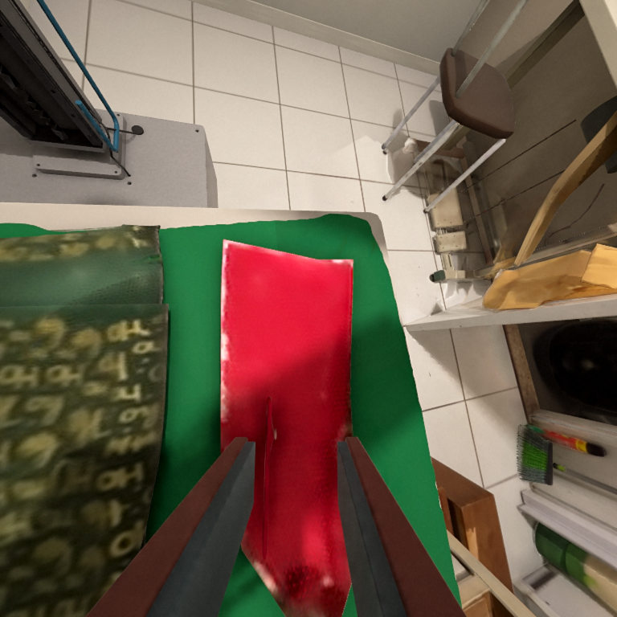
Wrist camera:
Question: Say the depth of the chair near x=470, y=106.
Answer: approx. 81.8 cm

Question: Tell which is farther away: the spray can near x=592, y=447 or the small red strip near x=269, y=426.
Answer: the spray can

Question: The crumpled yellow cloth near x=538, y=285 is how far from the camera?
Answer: approx. 63.8 cm

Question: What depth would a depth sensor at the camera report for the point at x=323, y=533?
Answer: approx. 8.5 cm

